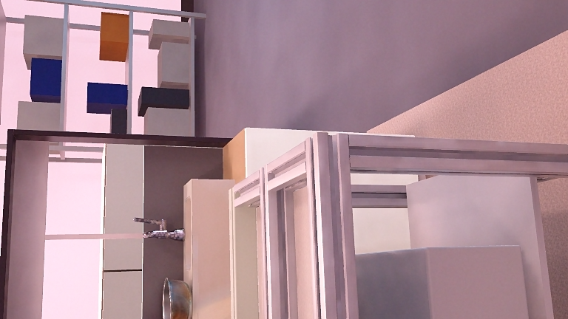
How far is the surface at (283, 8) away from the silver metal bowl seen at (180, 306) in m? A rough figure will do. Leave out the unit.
1.6
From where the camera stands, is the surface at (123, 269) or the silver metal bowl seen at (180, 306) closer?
silver metal bowl seen at (180, 306)
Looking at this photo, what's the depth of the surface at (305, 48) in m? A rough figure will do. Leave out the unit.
2.2
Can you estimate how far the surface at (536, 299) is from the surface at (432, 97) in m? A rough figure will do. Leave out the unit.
0.7
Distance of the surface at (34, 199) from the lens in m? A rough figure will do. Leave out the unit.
1.3
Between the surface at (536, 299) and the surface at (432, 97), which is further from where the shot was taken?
surface at (432, 97)
